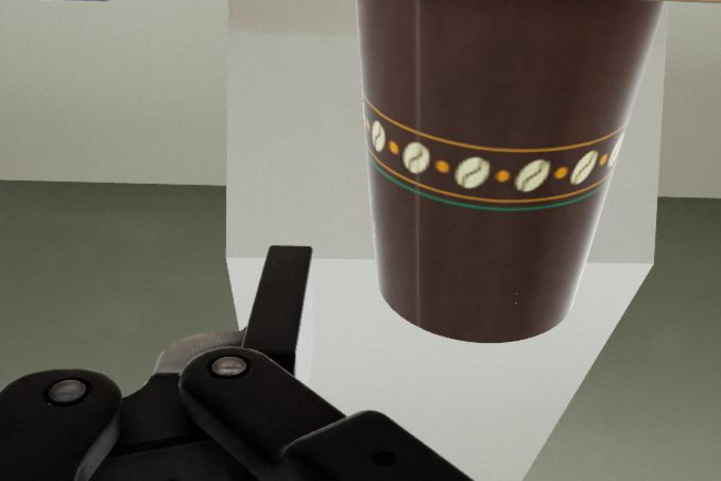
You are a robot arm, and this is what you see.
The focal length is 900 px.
Question: how far to strafe and how far to raise or lower to aim at the spot at (573, 62)
Answer in inches. Leave out the unit. Count right and down as positive.
Answer: [+0.5, -1.2]

Question: Give the lateral move that would center the gripper on the spot at (431, 18). Answer in inches. Leave out the unit. Positive means right.
Answer: -0.8

Question: Using the camera on the wrist, should the hand be nudged up or down to point right at the spot at (431, 18)?
Answer: up

